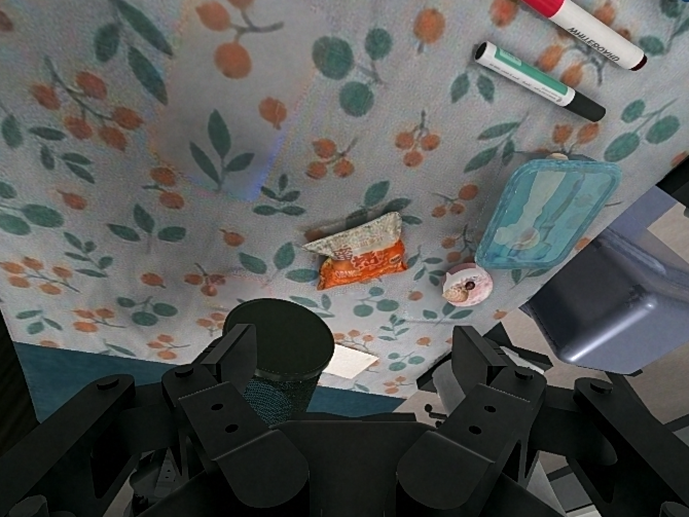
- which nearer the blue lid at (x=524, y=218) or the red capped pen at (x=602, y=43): red capped pen
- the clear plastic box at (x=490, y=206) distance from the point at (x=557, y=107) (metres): 0.113
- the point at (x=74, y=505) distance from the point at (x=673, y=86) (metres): 0.492
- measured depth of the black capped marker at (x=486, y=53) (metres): 0.265
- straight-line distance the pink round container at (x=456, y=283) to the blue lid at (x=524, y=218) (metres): 0.126
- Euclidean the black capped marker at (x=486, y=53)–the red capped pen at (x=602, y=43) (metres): 0.097
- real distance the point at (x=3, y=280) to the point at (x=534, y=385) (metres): 0.584
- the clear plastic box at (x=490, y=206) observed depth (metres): 0.367
